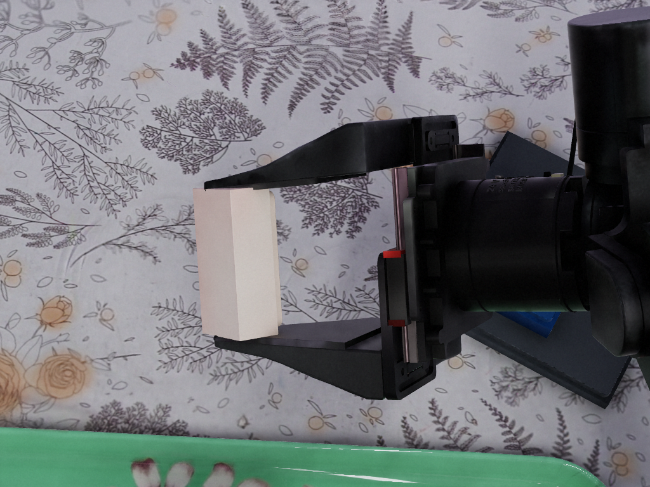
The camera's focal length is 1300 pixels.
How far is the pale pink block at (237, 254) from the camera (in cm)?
54.7
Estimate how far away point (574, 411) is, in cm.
74.4
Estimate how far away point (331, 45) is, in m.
0.835
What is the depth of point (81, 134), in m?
0.805
